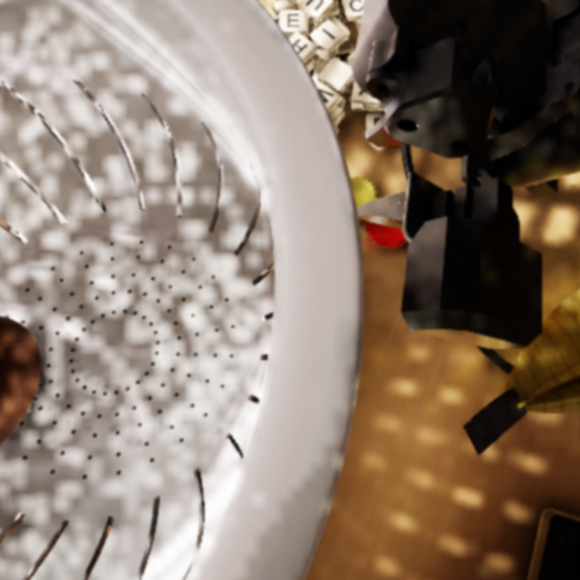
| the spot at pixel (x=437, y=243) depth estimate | 0.15 m |
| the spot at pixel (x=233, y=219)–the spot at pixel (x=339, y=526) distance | 0.18 m |
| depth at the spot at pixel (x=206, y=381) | 0.26 m |
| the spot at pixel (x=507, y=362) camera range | 0.25 m |
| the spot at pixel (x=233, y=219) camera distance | 0.25 m |
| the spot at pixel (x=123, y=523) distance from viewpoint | 0.25 m |
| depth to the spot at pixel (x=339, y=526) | 0.27 m |
